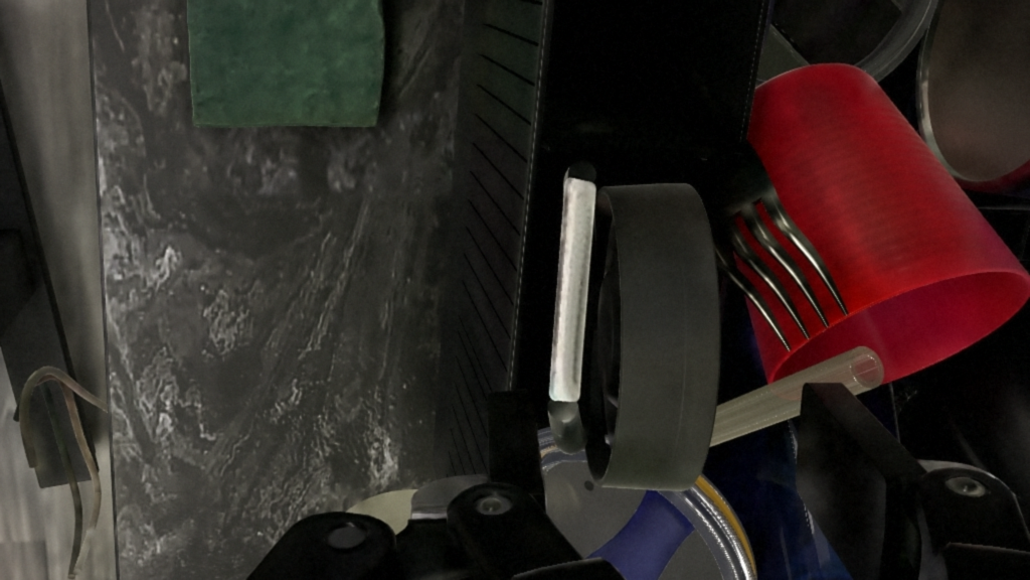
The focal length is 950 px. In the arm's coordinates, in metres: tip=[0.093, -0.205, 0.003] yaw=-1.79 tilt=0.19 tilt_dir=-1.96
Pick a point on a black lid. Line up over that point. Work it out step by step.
Black lid: pixel (661, 415)
Going straight down, the gripper lands at: (577, 330)
Error right in the picture ≈ 0.015 m
Error up in the picture ≈ -0.016 m
Picture right, in the arm's axes = (cos(yaw), sin(yaw)) = (cos(-1.79), sin(-1.79)) = (-0.217, -0.976)
Picture up, in the arm's axes = (-sin(yaw), cos(yaw)) = (0.976, -0.217)
Move = error right * picture right + error up * picture up = 0.015 * (-0.217, -0.976) + (-0.016) * (0.976, -0.217) = (-0.019, -0.011) m
Target = tip + move = (0.093, -0.205) + (-0.019, -0.011) = (0.074, -0.216) m
Length of the move = sqrt((-0.019)^2 + (-0.011)^2) = 0.022 m
Lined up to begin with (within 0.02 m)? 0.022 >= 0.02, so no
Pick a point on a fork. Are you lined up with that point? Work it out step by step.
Fork: pixel (720, 186)
Going straight down, the gripper lands at: (577, 330)
Error right in the picture ≈ 0.050 m
Error up in the picture ≈ 0.023 m
Picture right, in the arm's axes = (cos(yaw), sin(yaw)) = (cos(-1.79), sin(-1.79)) = (-0.217, -0.976)
Picture up, in the arm's axes = (-sin(yaw), cos(yaw)) = (0.976, -0.217)
Move = error right * picture right + error up * picture up = 0.050 * (-0.217, -0.976) + 0.023 * (0.976, -0.217) = (0.012, -0.054) m
Target = tip + move = (0.093, -0.205) + (0.012, -0.054) = (0.105, -0.259) m
Length of the move = sqrt(0.012^2 + (-0.054)^2) = 0.055 m
Lined up (within 0.02 m)? 0.055 >= 0.02, so no
